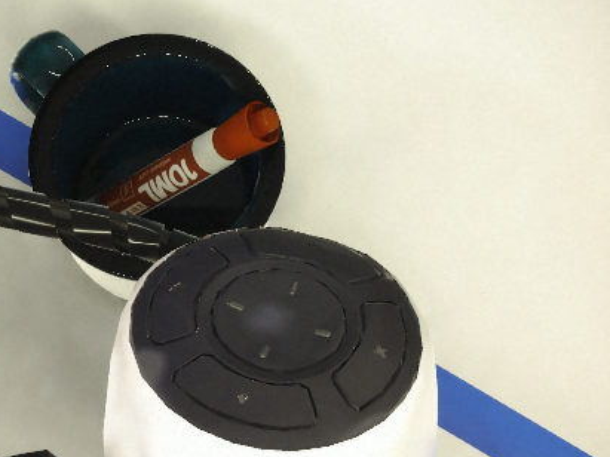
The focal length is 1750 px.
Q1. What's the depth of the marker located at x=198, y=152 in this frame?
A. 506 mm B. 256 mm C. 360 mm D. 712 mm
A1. D

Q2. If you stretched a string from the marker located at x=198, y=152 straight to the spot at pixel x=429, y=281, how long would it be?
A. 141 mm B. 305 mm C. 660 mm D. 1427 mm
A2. A

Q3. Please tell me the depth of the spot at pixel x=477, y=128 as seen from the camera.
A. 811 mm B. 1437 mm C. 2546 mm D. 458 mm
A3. A

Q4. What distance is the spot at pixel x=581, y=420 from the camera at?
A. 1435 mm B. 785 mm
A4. B

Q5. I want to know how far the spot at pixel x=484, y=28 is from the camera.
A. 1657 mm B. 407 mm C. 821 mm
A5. C

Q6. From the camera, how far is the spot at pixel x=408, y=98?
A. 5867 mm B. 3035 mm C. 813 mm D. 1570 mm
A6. C

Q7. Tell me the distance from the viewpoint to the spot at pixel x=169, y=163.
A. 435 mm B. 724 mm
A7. B

